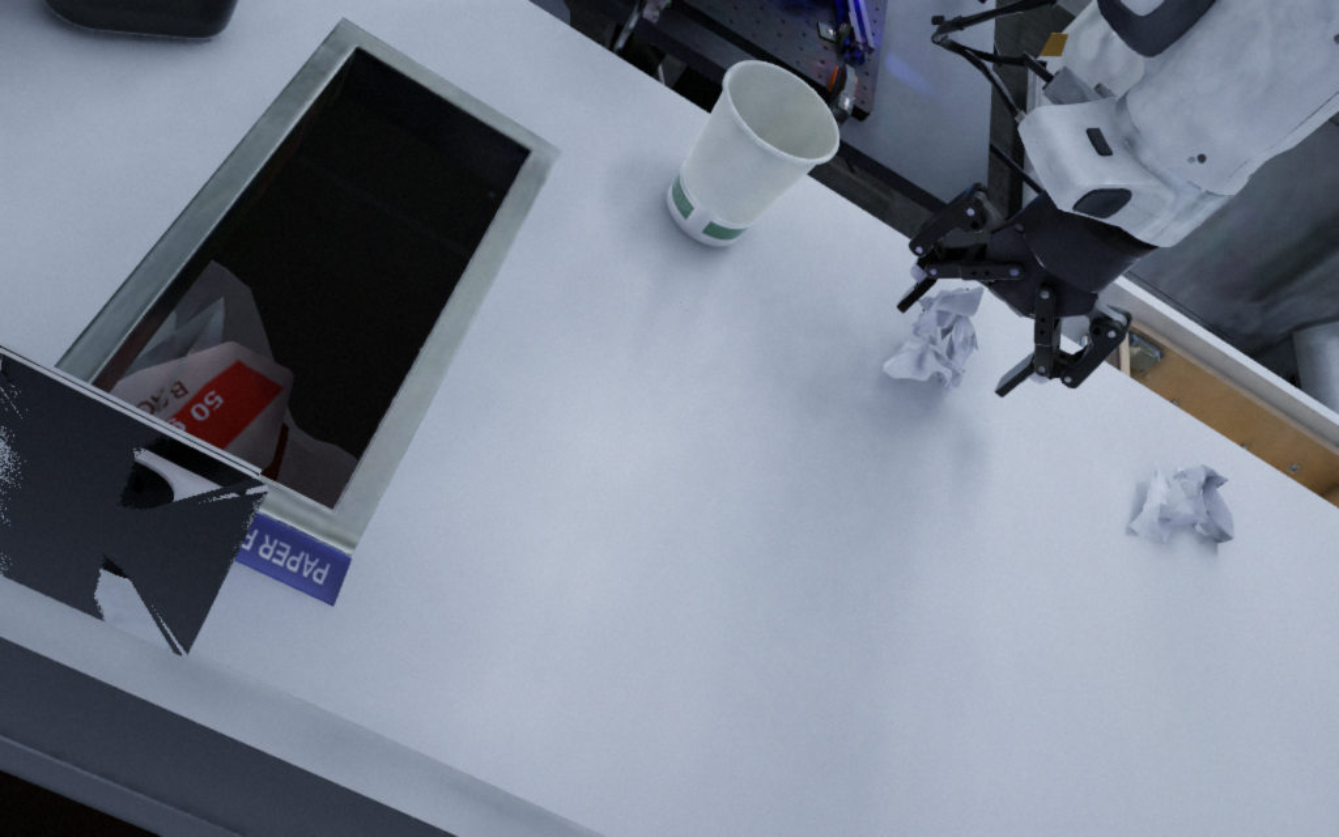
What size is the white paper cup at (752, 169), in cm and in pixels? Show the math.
True size ≈ 12.7 cm
Edges: (716, 245), (798, 77)
Size in the image = sqrt((798 - 716)^2 + (245 - 77)^2) = 187 px
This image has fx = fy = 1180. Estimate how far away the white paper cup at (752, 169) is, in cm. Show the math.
Depth = focal length * true size / size in the image = 1180 * 12.7 / 187 = 80.1 cm
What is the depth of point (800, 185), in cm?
92.6
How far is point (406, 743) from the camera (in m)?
0.545
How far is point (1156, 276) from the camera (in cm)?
243.3
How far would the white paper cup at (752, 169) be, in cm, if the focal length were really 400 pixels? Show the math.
Depth = focal length * true size / size in the image = 400 * 12.7 / 187 = 27.2 cm
